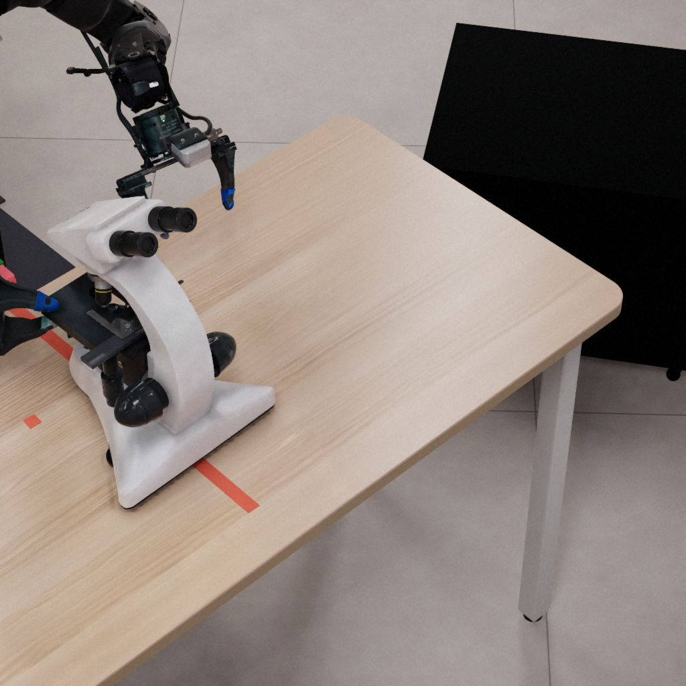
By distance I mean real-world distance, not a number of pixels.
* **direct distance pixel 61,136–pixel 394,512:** 4 ft.
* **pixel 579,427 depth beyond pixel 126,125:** 4 ft.
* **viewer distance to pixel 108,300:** 8 ft.
